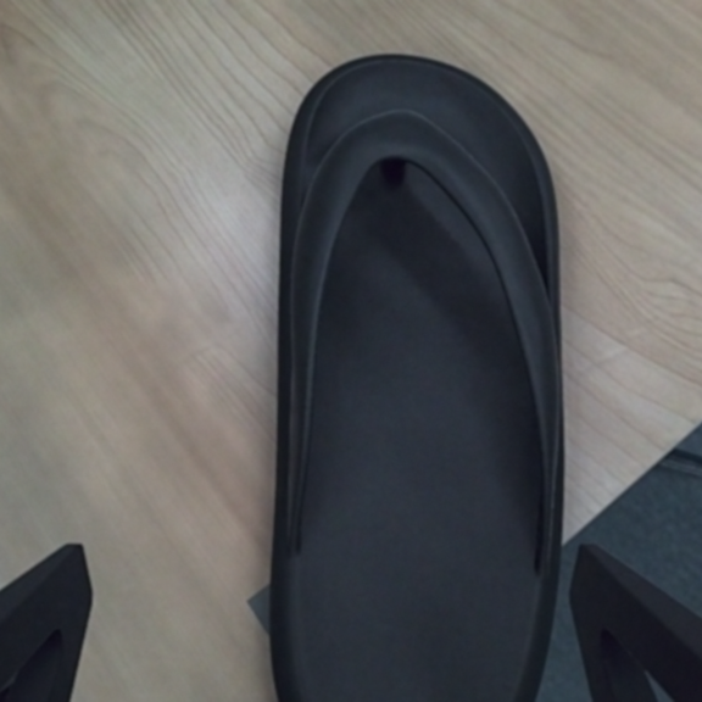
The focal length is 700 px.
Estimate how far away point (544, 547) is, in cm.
22.3
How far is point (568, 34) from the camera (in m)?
0.349
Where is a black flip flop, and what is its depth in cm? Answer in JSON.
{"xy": [404, 183], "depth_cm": 29.2}
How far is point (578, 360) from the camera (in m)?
0.282
